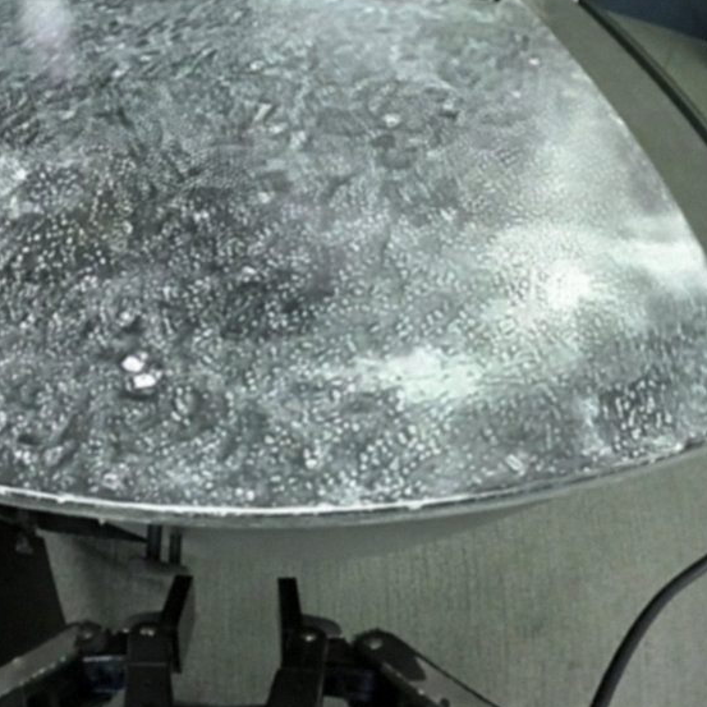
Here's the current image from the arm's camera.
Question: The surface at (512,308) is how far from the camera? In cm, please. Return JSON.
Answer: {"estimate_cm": 17.2}

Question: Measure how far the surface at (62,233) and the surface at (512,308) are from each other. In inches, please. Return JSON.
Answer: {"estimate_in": 6.6}

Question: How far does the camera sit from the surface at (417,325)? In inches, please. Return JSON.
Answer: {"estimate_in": 6.4}

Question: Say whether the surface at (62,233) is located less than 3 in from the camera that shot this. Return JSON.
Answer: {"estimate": false}

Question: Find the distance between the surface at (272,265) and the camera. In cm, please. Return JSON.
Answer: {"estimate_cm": 16.5}

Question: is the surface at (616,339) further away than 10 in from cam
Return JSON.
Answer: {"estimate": false}

